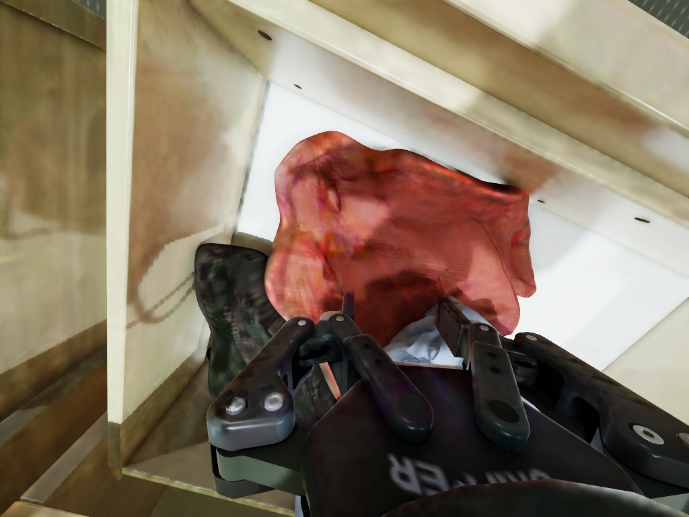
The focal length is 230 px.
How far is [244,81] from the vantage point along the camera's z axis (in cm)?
18.8

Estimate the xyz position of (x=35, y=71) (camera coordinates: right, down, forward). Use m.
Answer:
(-0.211, -0.128, 0.154)

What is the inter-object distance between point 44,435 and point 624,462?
1.462 ft

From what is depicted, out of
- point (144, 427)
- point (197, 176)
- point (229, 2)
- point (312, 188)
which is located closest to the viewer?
point (229, 2)

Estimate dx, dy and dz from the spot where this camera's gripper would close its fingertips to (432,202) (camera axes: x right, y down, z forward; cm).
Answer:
(5.0, -8.7, 5.2)

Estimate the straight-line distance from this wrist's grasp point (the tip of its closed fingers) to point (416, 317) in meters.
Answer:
0.08

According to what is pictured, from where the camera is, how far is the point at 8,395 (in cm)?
21.7

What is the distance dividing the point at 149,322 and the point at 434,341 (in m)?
0.24

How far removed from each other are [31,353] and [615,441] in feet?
1.38

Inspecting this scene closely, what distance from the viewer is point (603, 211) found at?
16.0 centimetres

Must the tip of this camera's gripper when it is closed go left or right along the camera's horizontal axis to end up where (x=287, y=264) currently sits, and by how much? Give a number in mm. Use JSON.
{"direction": "left", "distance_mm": 93}

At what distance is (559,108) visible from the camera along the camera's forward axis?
0.09 metres

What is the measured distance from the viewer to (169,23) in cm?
11.2

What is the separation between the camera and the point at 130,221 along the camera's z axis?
0.441 feet

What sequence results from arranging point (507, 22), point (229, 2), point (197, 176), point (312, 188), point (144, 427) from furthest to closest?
point (144, 427)
point (312, 188)
point (197, 176)
point (229, 2)
point (507, 22)

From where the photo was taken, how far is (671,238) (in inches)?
6.05

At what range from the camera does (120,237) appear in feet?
0.45

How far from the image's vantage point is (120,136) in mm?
115

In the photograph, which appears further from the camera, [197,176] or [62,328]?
[62,328]

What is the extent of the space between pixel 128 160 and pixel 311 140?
0.462 feet

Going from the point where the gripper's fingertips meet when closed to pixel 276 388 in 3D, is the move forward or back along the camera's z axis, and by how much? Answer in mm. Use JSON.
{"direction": "back", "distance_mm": 93}

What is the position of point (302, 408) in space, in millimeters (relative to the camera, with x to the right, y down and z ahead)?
(-49, 175, 263)

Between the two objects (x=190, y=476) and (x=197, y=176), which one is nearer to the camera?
(x=197, y=176)

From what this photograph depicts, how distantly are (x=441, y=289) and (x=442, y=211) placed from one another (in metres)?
0.08

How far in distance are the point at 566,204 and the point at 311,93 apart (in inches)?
9.24

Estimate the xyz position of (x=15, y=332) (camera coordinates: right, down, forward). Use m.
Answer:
(-0.295, 0.066, 0.202)

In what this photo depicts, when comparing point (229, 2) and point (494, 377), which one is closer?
point (494, 377)
